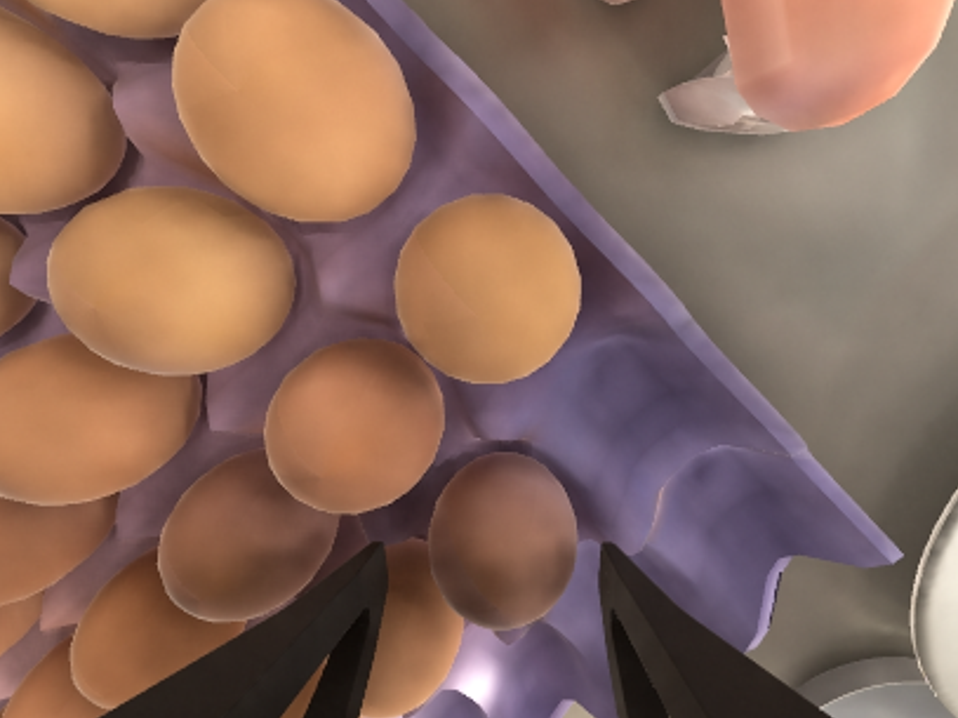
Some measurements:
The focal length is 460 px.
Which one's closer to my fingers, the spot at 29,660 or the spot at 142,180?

The spot at 142,180.

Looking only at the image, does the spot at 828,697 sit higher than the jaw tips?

No.

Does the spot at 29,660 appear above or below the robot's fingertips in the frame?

Below.

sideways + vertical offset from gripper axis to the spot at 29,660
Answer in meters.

Left 0.163 m, then down 0.064 m.

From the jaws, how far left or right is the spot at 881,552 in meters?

Right 0.104 m.

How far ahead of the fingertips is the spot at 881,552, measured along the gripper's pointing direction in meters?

0.007 m.

